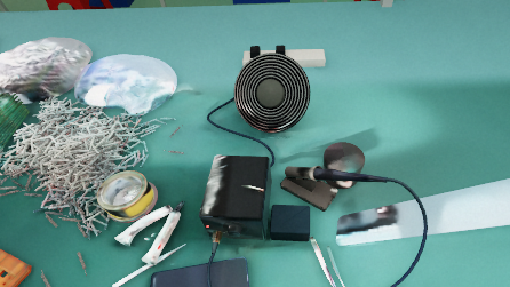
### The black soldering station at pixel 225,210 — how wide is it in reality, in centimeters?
Approximately 11.9 cm.

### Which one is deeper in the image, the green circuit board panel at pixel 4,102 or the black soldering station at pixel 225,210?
The green circuit board panel is farther.

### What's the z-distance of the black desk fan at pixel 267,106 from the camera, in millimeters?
About 674 mm.

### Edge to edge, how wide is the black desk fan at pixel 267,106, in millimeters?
My estimate is 182 mm.

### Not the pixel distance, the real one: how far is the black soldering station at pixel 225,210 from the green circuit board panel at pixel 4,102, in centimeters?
Just about 71.9 cm.

